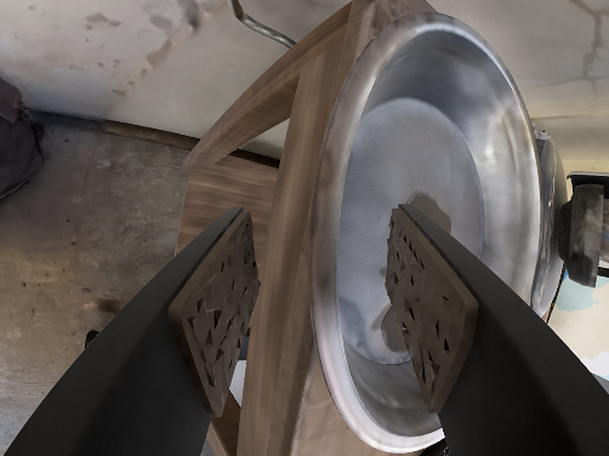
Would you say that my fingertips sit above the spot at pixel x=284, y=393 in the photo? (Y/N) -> Y.
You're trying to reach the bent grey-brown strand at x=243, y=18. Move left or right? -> It's left for the bent grey-brown strand at x=243, y=18.
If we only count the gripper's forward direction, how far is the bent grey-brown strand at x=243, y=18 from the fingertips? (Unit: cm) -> It's 16.9 cm.
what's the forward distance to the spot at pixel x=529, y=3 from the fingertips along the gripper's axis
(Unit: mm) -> 128 mm more.
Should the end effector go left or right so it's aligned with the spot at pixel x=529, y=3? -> The spot at pixel x=529, y=3? right.
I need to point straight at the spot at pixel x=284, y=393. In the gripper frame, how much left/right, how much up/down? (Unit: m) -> Shift 0.016 m to the left and 0.073 m down.
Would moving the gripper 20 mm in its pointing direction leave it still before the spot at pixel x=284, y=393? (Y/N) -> N
